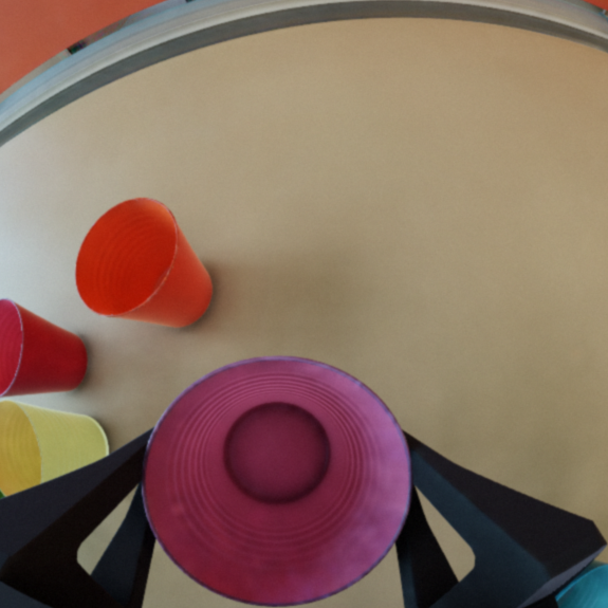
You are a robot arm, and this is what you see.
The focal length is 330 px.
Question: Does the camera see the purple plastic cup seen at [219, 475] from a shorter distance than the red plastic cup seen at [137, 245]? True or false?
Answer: true

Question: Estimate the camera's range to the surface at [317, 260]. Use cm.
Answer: 24.4 cm

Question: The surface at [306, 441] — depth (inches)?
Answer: 6.2 in

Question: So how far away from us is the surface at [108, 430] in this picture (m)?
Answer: 0.222 m

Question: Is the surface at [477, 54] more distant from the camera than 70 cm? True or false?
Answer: false

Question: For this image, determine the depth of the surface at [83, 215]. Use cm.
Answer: 28.5 cm

